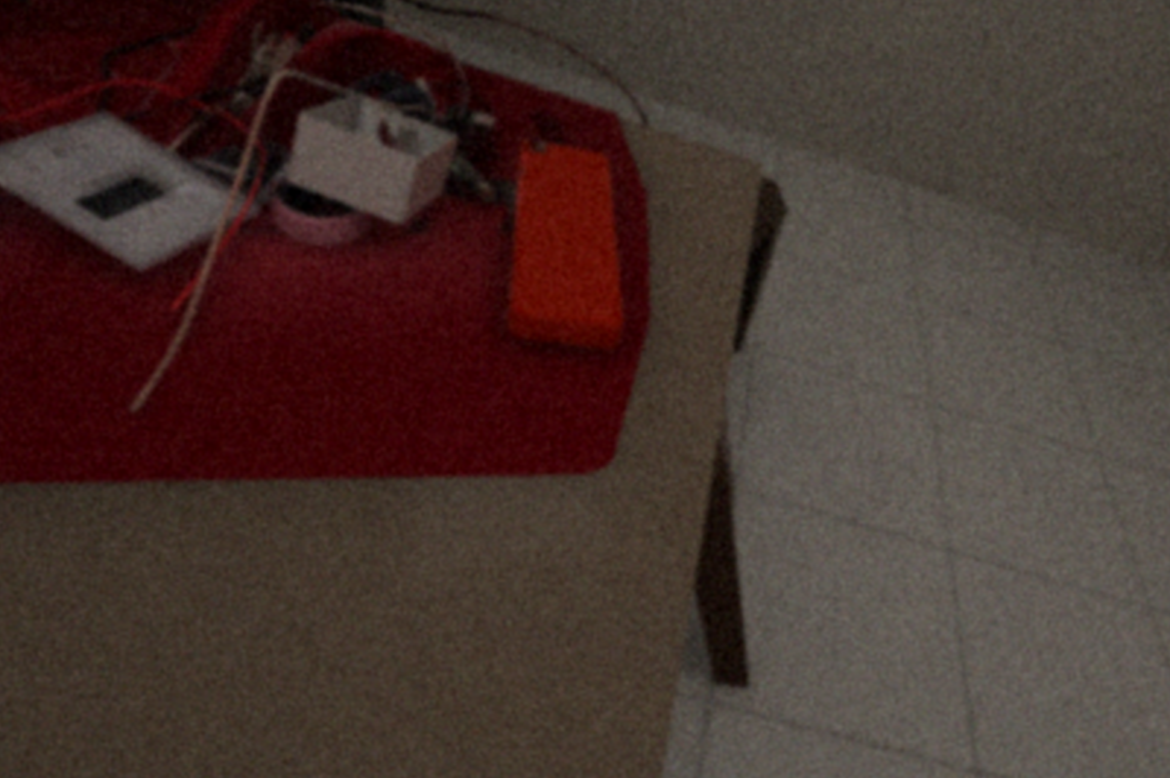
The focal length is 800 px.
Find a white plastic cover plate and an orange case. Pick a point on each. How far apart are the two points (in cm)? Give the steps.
White plastic cover plate: at (191, 194), depth ≈ 51.5 cm
Orange case: at (571, 285), depth ≈ 54.5 cm
Difference across the image ≈ 24.6 cm
Depth difference = 54.5 - 51.5 = 3.0 cm
Distance = √(difference across the image² + depth difference²) = √(24.6² + 3.0²) = 24.8 cm
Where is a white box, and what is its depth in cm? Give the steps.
Position in the image: (352, 138)
Opposite edges: (295, 128), (444, 184)
Size in pixels = √((444 - 295)² + (184 - 128)²) = 159 px
Actual size ≈ 10.8 cm
Depth = focal length · actual size / size in pixels = 800 · 10.8 / 159 = 54.3 cm
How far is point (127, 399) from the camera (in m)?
0.421
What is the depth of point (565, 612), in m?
0.405
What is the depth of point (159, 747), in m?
0.317
